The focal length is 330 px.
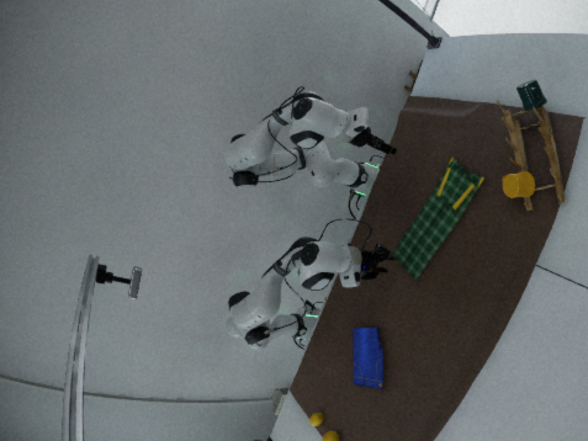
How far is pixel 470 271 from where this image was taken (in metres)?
0.93

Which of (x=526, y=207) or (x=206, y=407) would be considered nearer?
(x=526, y=207)

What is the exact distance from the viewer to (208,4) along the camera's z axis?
131.4 centimetres

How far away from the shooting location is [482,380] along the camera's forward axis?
796 millimetres

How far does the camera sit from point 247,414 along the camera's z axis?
226.9 centimetres

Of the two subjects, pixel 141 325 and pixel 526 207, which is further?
pixel 141 325

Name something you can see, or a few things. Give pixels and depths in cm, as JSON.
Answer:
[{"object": "blue denim garment", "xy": [364, 372], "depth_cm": 120.1}, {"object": "wooden peg rack", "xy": [554, 159], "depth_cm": 70.0}]

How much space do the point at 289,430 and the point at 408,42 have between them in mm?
2432

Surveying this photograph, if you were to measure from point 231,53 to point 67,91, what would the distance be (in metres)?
0.81

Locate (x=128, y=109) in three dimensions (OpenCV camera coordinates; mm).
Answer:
(-773, -487, 1345)

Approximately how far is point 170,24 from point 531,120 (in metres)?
1.53

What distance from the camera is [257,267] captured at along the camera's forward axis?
190.7cm

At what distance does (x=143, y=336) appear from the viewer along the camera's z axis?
172.5 centimetres

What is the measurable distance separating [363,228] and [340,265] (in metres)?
0.47

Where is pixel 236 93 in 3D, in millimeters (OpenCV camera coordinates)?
(-298, -614, 1532)

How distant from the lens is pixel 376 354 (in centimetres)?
117.0

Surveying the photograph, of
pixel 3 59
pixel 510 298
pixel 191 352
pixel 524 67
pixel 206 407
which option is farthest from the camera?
pixel 206 407

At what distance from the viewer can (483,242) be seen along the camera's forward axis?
907 mm
